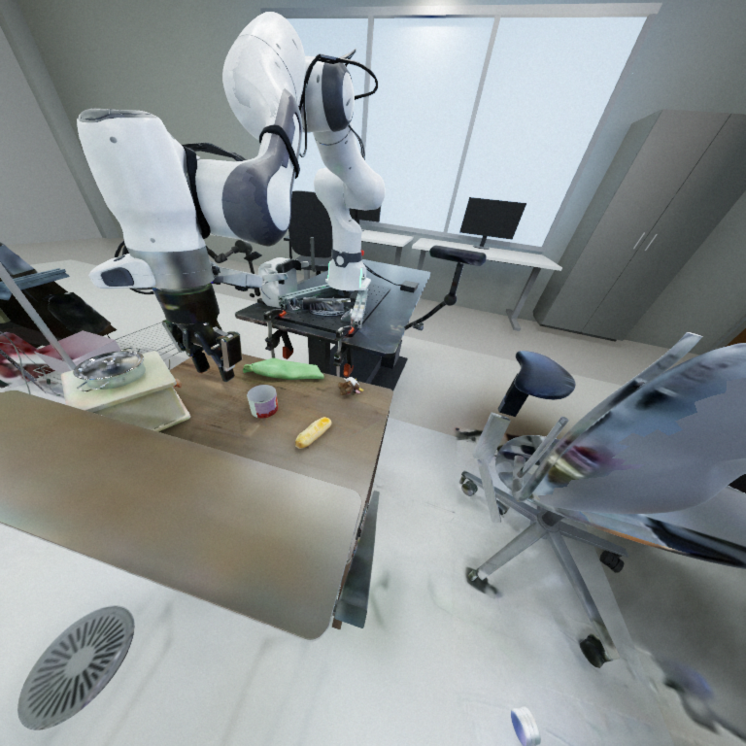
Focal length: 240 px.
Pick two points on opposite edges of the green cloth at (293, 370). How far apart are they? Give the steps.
Real size ≈ 20.8 cm
Opposite edges: (247, 364), (323, 375)
Size in the image = √((323 − 247)² + (375 − 364)²) = 77 px
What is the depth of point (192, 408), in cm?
58.8
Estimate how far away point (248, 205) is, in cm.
31.8
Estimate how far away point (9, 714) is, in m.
0.62
